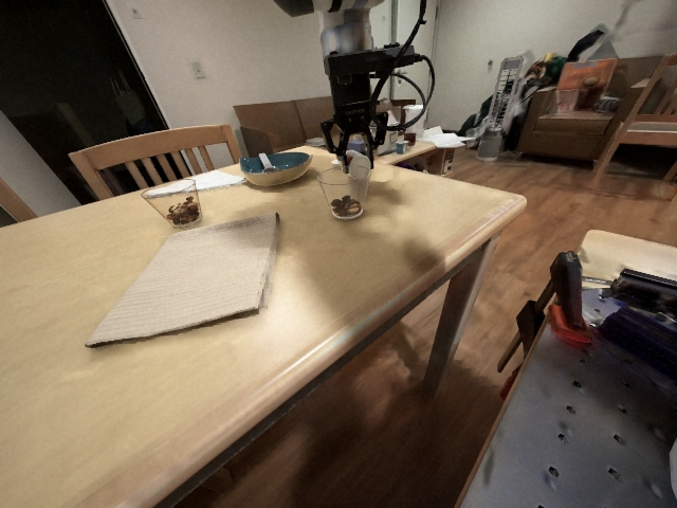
- the wooden dining chair located at 216,132 z-depth: 85 centimeters
- the white towel located at 244,259 or the white napkin located at 230,180 farther away: the white napkin
- measured depth of the clear cup located at 345,201: 36 centimeters
- the blue dish located at 252,166 distance from lens: 64 centimeters
- depth to the point at 24,428: 18 centimeters
- distance from camera to the point at 367,495: 66 centimeters
